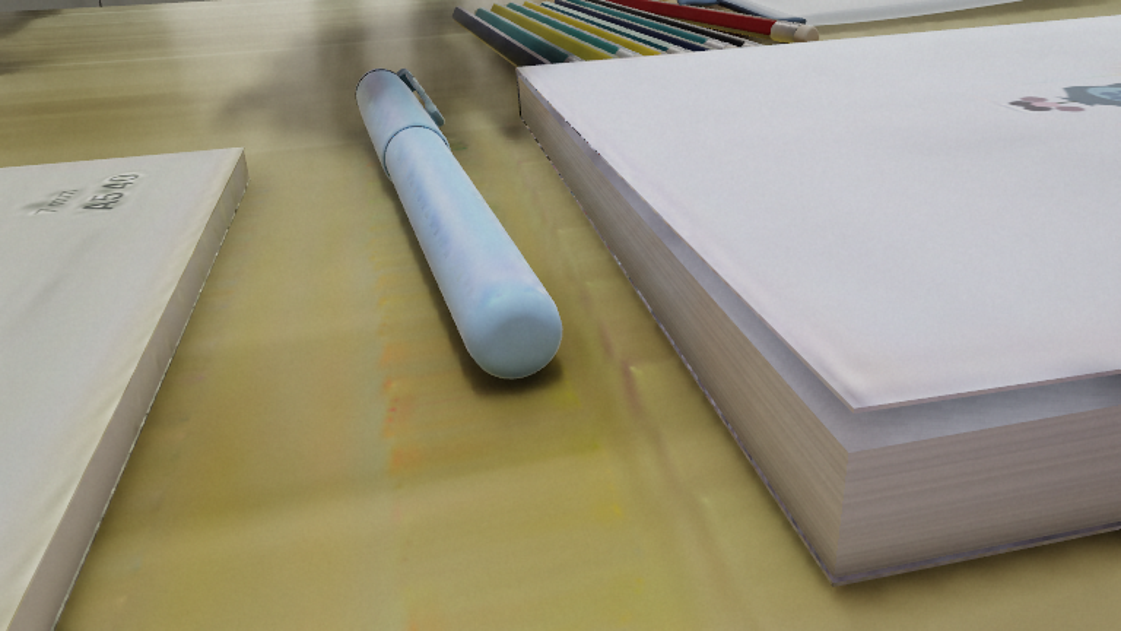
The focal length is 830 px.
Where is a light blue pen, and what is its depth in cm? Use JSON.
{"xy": [486, 323], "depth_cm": 9.4}
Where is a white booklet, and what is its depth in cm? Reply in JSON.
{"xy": [902, 357], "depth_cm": 6.7}
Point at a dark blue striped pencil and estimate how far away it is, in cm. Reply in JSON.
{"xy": [480, 29], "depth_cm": 33.7}
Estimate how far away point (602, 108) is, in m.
0.162
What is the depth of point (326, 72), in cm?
29.4
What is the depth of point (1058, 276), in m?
0.080
